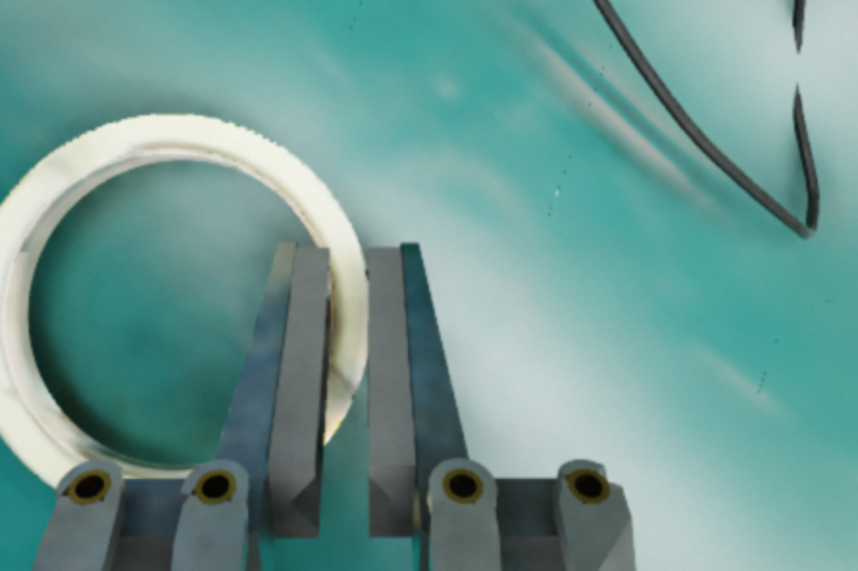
how far forward must the claw go to be level with the black cables near (797, 114)
Report lengths in m.
Looks like 0.047 m.

Where does the black cables near (797, 114) sit laterally compared with the fingertips? Report lengths in m.
I'd say 0.122 m right.

